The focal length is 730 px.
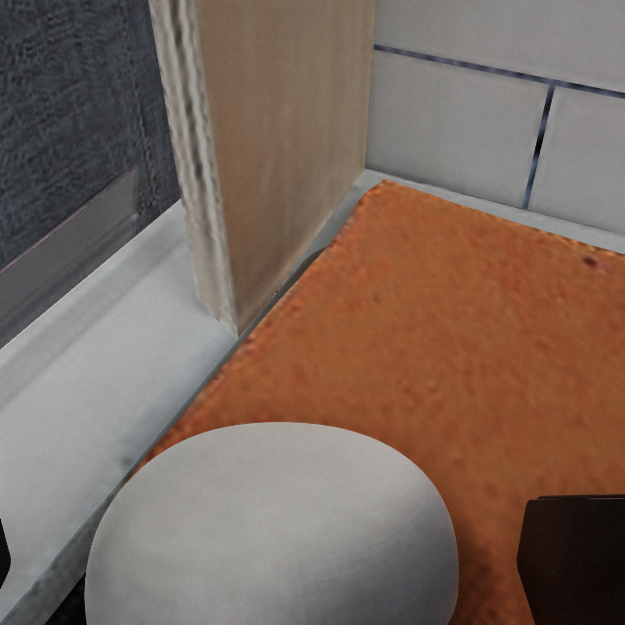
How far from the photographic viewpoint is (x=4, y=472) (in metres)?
0.136

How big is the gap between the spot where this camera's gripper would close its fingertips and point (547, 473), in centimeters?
4.9

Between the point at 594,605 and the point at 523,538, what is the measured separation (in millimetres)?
23

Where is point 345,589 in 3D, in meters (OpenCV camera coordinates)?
(0.003, 0.027, 0.072)

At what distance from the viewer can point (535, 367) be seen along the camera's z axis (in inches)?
5.31

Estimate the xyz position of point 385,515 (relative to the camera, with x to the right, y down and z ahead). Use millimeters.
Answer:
(8, 22, 79)

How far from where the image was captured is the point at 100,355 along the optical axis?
0.519 feet

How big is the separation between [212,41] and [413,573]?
0.292 ft

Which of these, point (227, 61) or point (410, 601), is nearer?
point (410, 601)

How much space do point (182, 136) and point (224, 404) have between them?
2.03 inches

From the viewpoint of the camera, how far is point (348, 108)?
0.608 ft

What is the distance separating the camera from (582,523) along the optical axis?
75 millimetres

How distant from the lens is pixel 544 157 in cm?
18.6

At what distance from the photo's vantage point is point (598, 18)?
0.526 feet

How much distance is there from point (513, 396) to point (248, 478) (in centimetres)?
6.5

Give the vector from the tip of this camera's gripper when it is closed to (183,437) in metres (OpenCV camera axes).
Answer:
(-0.016, -0.007, 0.028)

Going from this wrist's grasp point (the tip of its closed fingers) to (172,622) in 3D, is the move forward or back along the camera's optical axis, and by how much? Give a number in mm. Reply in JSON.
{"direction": "back", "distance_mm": 25}

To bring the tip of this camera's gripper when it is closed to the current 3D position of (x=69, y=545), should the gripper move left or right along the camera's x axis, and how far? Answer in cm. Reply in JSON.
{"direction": "left", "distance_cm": 3.3}

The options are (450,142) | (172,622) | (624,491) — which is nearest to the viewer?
(172,622)

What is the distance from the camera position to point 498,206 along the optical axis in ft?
0.653

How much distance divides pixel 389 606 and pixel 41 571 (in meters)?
0.072

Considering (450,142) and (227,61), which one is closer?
(227,61)

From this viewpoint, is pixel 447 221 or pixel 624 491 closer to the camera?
pixel 624 491

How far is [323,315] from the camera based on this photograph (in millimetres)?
147

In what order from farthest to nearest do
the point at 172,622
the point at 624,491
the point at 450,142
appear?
the point at 450,142 > the point at 624,491 > the point at 172,622

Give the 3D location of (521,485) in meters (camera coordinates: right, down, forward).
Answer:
(0.033, 0.027, 0.115)
